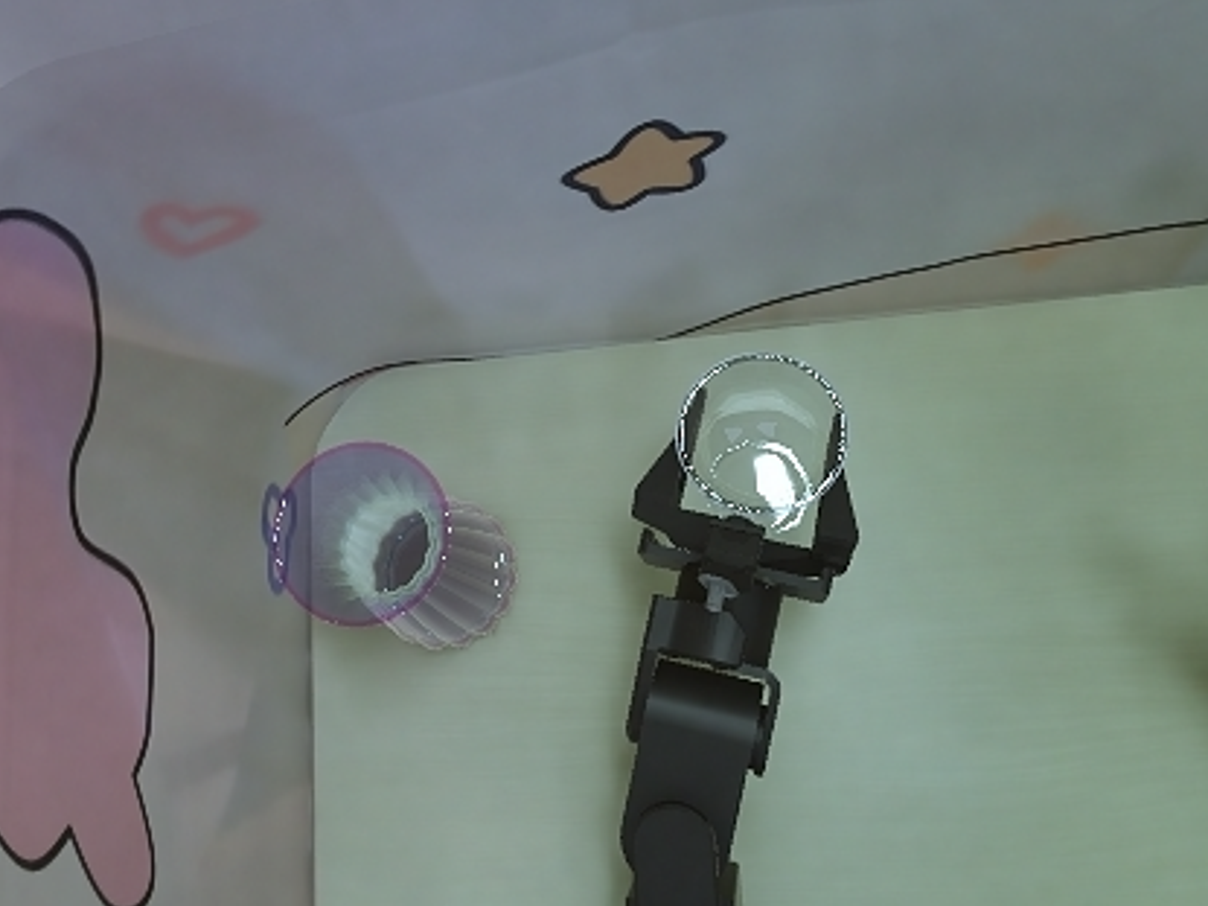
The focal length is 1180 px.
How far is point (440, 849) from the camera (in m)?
0.820
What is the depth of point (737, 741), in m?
0.607
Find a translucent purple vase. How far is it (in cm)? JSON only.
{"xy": [342, 554], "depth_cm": 70.8}
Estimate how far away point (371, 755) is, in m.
0.843
